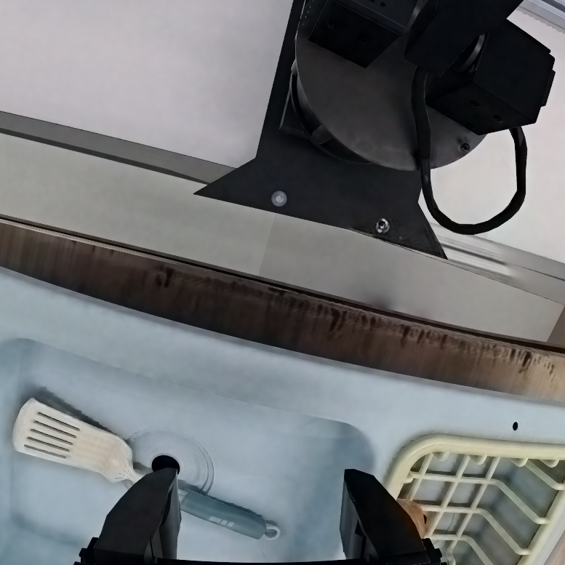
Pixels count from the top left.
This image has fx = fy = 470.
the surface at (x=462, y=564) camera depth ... 30.6 cm
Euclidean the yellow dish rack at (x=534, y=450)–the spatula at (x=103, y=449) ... 25.3 cm
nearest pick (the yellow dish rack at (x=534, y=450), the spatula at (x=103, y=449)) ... The yellow dish rack
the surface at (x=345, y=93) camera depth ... 19.0 cm
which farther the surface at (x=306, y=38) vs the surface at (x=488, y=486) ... The surface at (x=488, y=486)
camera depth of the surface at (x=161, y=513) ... 12.0 cm
